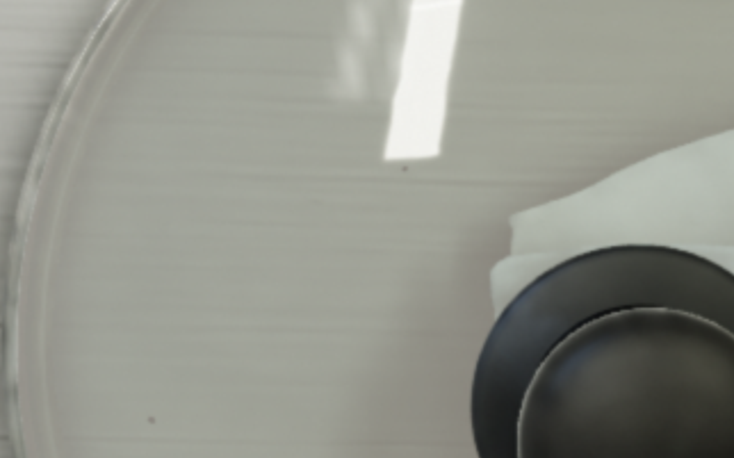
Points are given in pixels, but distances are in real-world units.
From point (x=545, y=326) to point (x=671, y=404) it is 3.2 centimeters.
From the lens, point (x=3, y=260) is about 27.7 centimeters away.
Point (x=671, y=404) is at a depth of 21.2 centimeters.
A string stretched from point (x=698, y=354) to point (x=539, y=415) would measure 2.8 centimeters.
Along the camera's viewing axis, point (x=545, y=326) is 23.6 centimeters out.
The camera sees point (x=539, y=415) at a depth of 21.7 centimeters.
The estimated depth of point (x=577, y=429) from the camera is 21.5 centimeters.
